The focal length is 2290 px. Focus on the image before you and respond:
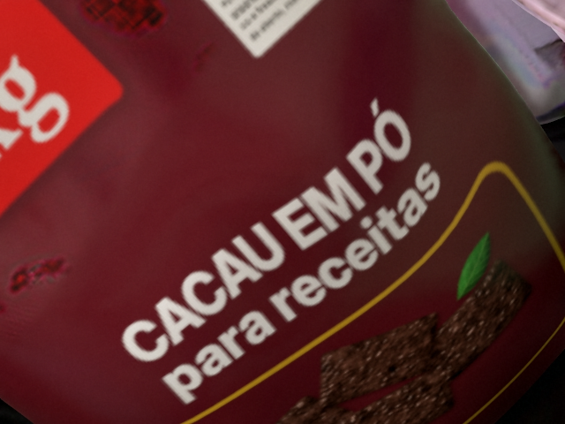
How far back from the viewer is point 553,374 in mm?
731

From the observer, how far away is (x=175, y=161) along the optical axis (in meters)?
0.584

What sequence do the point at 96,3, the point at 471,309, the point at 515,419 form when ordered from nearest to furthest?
the point at 96,3
the point at 471,309
the point at 515,419

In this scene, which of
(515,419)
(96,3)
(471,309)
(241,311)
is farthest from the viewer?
(515,419)

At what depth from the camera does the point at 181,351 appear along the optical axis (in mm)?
612

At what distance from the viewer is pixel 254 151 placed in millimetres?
591

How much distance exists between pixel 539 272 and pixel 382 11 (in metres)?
0.117

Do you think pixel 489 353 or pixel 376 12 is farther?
pixel 489 353

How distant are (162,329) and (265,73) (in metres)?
0.075

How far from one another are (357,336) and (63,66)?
12.5 centimetres

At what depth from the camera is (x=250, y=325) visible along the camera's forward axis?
24.36 inches

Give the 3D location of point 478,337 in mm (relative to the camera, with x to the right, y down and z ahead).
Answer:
(57, 37, 671)

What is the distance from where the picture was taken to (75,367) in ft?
1.976

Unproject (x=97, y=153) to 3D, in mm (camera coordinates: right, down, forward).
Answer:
(-47, -15, 577)

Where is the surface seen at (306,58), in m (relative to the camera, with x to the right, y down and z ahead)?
(0.006, -0.039, 0.588)

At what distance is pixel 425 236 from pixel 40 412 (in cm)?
11.6

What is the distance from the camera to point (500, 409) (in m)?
0.713

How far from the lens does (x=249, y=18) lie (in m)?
0.579

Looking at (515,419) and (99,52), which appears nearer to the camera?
(99,52)

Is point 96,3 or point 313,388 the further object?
point 313,388

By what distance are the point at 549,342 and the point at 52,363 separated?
18.0 cm

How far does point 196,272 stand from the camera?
1.978 ft

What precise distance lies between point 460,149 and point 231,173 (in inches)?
3.05
